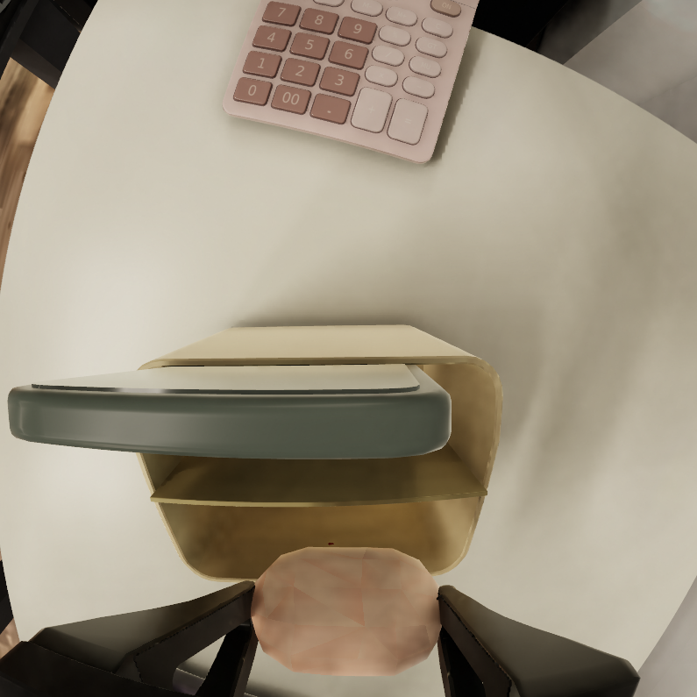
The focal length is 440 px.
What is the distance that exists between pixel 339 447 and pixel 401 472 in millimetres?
110

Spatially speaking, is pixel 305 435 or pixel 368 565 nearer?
pixel 305 435

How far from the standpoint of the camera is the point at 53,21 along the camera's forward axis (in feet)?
0.811

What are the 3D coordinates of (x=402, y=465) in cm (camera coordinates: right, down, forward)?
(2.1, 4.6, 16.9)

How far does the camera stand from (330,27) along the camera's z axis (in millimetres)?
193

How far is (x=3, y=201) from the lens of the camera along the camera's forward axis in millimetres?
917

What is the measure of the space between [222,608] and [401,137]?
8.60 inches

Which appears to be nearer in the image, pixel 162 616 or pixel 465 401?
pixel 162 616

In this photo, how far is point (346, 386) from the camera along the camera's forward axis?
0.069 m

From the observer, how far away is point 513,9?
70.4 centimetres

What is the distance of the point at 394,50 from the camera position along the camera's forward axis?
0.647 ft

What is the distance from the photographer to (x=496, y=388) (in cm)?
13.5

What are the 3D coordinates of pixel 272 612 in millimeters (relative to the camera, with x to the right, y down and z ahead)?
(-20, 67, 98)

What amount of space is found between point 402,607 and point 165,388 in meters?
0.078

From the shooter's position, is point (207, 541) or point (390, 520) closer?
point (207, 541)

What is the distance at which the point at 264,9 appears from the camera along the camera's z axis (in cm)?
19.0

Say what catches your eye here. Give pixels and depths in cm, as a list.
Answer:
- grey-green slab (420, 406): 6.0 cm
- pink calculator (385, 46): 19.6 cm

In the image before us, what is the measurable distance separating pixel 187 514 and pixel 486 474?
0.407ft
